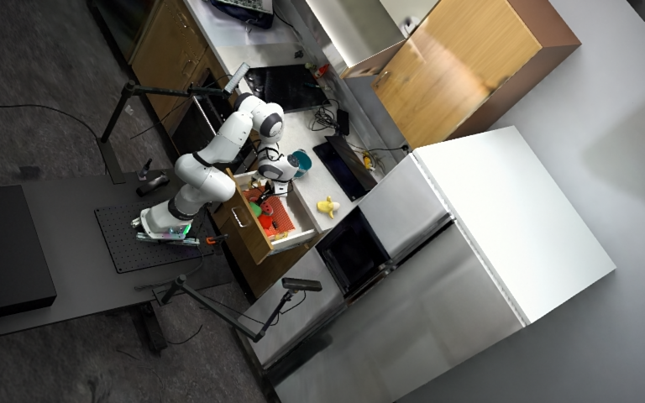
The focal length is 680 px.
Seen from the camera, of the black laptop seen at (357, 173) and the cabinet door seen at (433, 86) the further one is the black laptop.
The camera depth at the refrigerator door seen at (441, 285) is 2.62 m.
By my estimate, the spot at pixel (410, 210) is 2.66 m from the camera.
The spot at pixel (400, 112) sits 3.14 m from the camera.
By my estimate, the spot at pixel (273, 296) is 3.38 m from the camera.
From the lens, the spot at pixel (464, 19) is about 2.80 m away.
From the viewpoint of this photo, the spot at pixel (596, 44) is 2.79 m away.
